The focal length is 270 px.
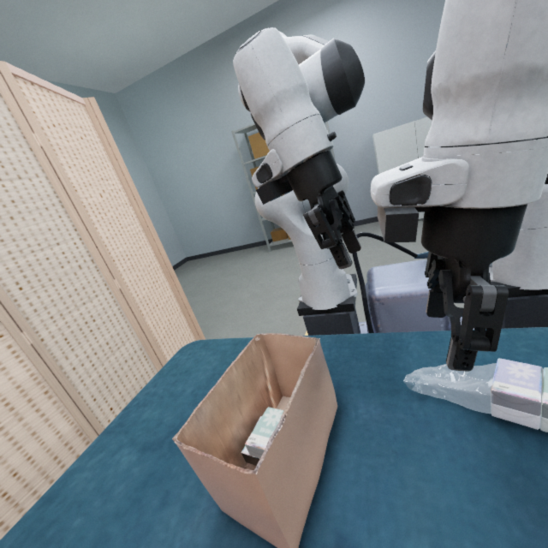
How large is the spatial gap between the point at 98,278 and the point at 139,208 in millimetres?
585

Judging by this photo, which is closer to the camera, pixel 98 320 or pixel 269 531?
pixel 269 531

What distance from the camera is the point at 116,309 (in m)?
1.192

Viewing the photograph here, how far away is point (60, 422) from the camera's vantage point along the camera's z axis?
0.917m

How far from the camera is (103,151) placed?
1.408m

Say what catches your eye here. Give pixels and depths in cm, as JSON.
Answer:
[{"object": "cardboard box", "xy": [210, 435], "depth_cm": 39.5}]

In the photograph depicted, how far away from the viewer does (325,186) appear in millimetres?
387

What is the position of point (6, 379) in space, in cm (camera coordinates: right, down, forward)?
(-80.4, 31.8, 81.3)

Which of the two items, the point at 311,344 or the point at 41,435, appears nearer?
the point at 311,344

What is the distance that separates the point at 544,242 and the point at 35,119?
1587 mm

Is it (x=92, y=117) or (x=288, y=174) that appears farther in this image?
(x=92, y=117)

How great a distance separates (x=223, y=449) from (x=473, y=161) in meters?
0.470

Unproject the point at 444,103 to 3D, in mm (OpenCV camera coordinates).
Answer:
(131, -131, 208)

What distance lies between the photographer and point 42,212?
3.205 ft

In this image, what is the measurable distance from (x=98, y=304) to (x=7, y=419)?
1.451 ft

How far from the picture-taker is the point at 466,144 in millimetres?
200

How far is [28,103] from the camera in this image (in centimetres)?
99.0

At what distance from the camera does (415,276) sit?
2.612ft
